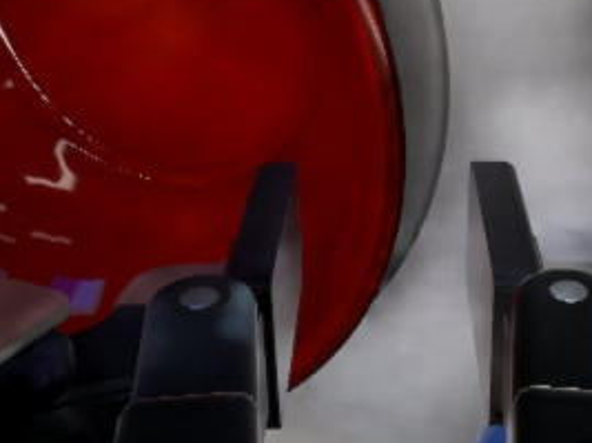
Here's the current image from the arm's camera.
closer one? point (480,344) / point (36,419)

Point (36,419).

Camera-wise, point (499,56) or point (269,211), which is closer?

Point (269,211).

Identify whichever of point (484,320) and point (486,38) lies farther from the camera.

Point (486,38).

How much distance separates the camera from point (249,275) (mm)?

About 118 mm.

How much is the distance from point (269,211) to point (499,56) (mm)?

About 68 mm.

